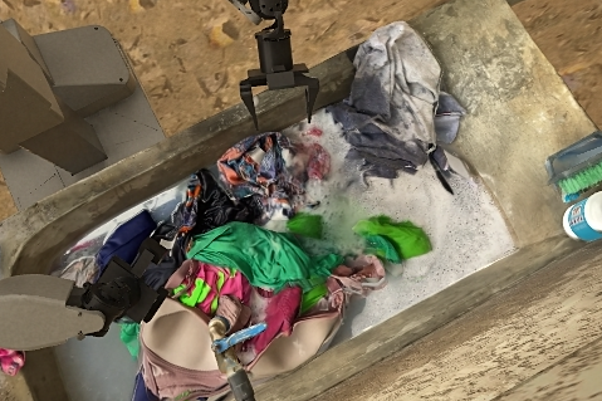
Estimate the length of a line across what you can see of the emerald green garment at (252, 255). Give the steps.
Real size ≈ 24.4 cm
Opposite edges: (202, 234), (320, 283)
Apparent size = sqrt((320 - 202)^2 + (283 - 234)^2) = 128 px
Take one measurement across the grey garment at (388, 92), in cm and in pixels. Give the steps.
Real size ≈ 29.3 cm
Opposite edges: (357, 51), (447, 167)
Apparent size = sqrt((447 - 357)^2 + (167 - 51)^2) = 147 px
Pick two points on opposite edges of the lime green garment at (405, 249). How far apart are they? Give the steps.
Real size ≈ 13.8 cm
Opposite edges: (376, 222), (429, 272)
Apparent size = sqrt((429 - 376)^2 + (272 - 222)^2) = 73 px
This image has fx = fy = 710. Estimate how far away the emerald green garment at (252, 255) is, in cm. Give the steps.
Depth = focal length * real size / apparent size = 710 * 24.4 / 128 = 135.3 cm
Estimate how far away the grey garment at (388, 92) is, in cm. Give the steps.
Depth = focal length * real size / apparent size = 710 * 29.3 / 147 = 141.5 cm
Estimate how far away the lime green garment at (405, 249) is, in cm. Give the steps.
Depth = focal length * real size / apparent size = 710 * 13.8 / 73 = 134.2 cm
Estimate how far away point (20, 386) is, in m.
1.272
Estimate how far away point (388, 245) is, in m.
1.379
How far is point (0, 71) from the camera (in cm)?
120.6
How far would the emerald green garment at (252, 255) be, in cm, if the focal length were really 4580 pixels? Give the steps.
Depth = focal length * real size / apparent size = 4580 * 24.4 / 128 = 873.1 cm
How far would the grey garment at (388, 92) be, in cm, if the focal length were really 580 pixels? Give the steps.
Depth = focal length * real size / apparent size = 580 * 29.3 / 147 = 115.6 cm
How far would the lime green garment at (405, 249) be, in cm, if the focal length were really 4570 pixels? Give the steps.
Depth = focal length * real size / apparent size = 4570 * 13.8 / 73 = 863.9 cm
